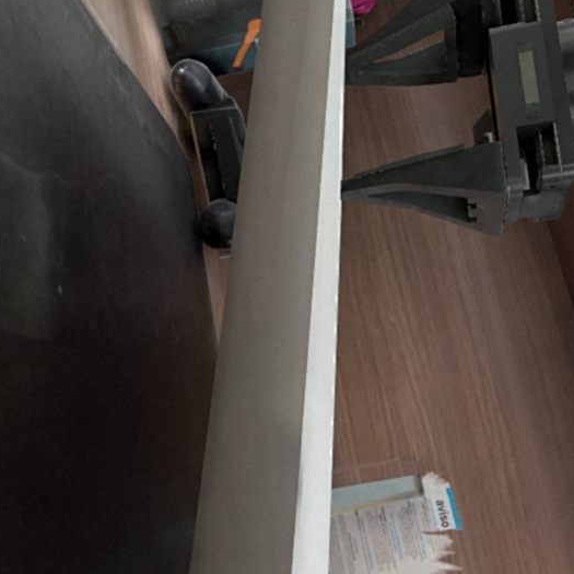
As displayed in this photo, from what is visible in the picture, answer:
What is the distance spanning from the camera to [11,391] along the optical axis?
15.0 centimetres

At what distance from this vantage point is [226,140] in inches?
16.18

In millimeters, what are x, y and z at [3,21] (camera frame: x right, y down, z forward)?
(-92, -88, 188)

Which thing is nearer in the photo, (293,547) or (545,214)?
(293,547)

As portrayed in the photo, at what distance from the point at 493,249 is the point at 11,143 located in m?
0.448

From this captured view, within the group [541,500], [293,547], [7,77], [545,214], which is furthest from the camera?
[541,500]

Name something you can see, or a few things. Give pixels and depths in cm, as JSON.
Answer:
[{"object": "beige-grey flat panel", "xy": [279, 457], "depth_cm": 9.4}]

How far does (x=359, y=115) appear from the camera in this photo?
0.565 m

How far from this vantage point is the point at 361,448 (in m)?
0.489

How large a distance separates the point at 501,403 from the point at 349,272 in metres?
0.187

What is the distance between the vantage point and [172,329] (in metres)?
0.296

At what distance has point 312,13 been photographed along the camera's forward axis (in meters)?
0.124

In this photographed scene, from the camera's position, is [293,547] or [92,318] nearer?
[293,547]

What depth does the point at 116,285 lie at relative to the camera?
23.4 centimetres

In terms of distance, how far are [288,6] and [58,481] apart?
0.466 feet

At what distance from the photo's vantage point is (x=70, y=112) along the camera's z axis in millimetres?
226

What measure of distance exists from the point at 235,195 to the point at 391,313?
0.200m

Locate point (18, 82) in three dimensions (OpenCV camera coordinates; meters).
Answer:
(-0.088, -0.068, 0.189)
